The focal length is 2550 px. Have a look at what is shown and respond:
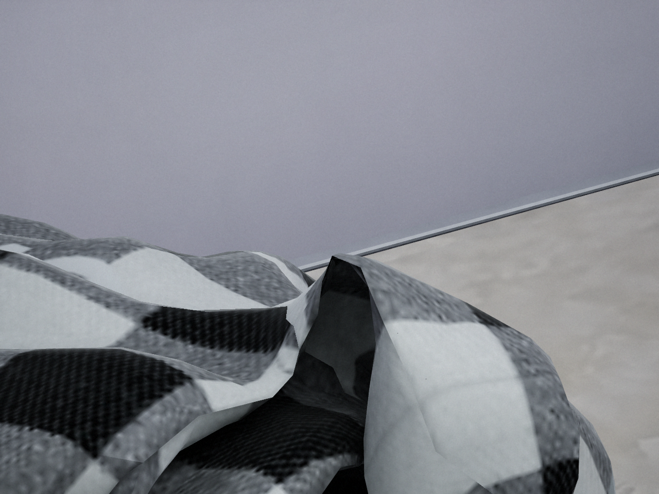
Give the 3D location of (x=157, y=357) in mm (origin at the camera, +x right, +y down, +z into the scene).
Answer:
(-35, 23, 518)

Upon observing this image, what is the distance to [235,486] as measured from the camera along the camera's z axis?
20.00 inches

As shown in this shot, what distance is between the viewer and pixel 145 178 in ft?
3.601

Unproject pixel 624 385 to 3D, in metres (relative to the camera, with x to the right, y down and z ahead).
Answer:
(0.115, 0.054, 0.997)

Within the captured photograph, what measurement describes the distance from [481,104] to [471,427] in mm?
651

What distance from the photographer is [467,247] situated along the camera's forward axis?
3.645 ft

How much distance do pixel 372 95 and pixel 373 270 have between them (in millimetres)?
609

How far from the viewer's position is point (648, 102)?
1.193 meters

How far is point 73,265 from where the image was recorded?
61.5cm

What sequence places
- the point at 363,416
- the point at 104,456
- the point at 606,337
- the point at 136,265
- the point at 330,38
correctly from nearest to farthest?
the point at 104,456 → the point at 363,416 → the point at 136,265 → the point at 606,337 → the point at 330,38

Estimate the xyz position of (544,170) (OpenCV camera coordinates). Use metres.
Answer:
(0.100, -0.036, 1.183)

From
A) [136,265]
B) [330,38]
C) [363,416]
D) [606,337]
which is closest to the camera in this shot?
[363,416]

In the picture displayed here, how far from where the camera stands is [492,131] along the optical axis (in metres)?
1.163

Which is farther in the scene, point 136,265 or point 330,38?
point 330,38

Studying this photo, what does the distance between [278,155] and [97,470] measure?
63.9cm

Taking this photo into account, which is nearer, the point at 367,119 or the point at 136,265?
the point at 136,265

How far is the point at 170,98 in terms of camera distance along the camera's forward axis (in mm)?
1087

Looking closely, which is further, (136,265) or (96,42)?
(96,42)

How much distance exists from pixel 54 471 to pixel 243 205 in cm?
64.0

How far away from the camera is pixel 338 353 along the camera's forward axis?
1.876 feet

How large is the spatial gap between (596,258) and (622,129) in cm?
11.8

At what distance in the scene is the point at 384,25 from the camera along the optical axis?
1117 mm
